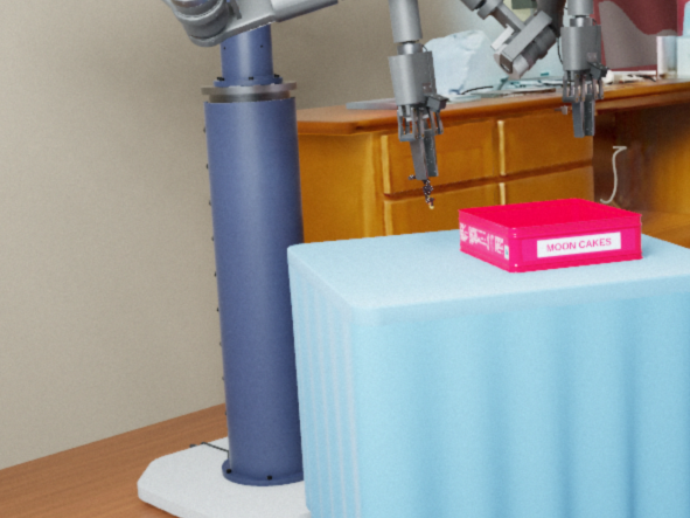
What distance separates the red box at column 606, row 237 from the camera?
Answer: 2.02 m.
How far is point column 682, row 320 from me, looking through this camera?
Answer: 1.92 m.
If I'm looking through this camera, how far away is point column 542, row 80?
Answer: 3.64 m.
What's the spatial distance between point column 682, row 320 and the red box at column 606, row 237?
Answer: 0.19 m.
